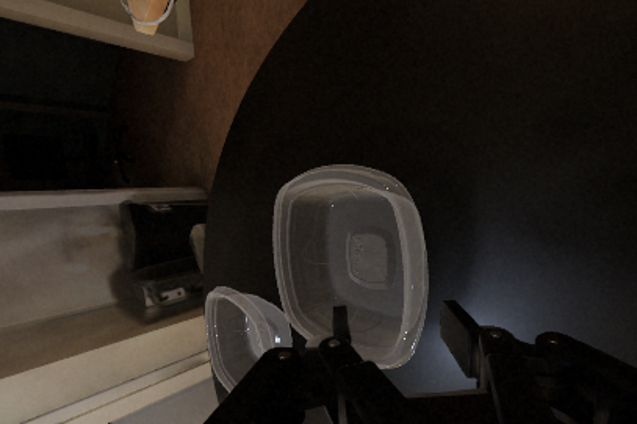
The approach depth from the fingertips to the surface at (x=514, y=7) is about seven centimetres.
The surface at (x=600, y=102) is positioned to the gripper's right.
Measured from the camera, the surface at (x=600, y=102) is nineteen centimetres away.
The lateral correction needed for the surface at (x=514, y=7) is to the right.
